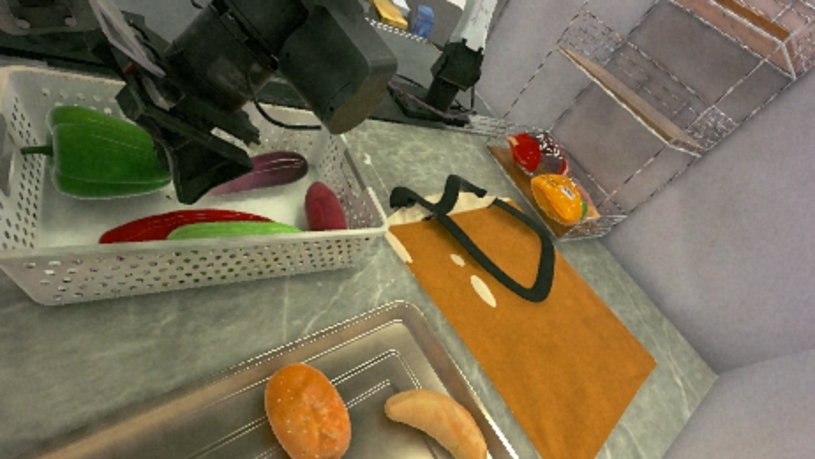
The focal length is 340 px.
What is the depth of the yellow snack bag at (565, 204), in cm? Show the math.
True size ~ 11.2 cm
Endpoints: (549, 174), (576, 224)
Size in pixels = sqrt((576 - 549)**2 + (224 - 174)**2) = 57 px
Depth = focal length * true size / size in pixels = 340 * 11.2 / 57 = 66.8 cm
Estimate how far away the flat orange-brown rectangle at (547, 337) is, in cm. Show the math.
True size ~ 43.1 cm
Endpoints: (444, 191), (613, 430)
Size in pixels = sqrt((613 - 444)**2 + (430 - 191)**2) = 293 px
Depth = focal length * true size / size in pixels = 340 * 43.1 / 293 = 50.0 cm
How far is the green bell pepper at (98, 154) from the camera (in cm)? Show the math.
True size ~ 8.1 cm
Endpoints: (84, 199), (112, 115)
Size in pixels = sqrt((112 - 84)**2 + (199 - 115)**2) = 89 px
Depth = focal length * true size / size in pixels = 340 * 8.1 / 89 = 30.9 cm
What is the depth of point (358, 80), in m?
0.230
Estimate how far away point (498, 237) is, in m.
0.602
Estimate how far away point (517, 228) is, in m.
0.654
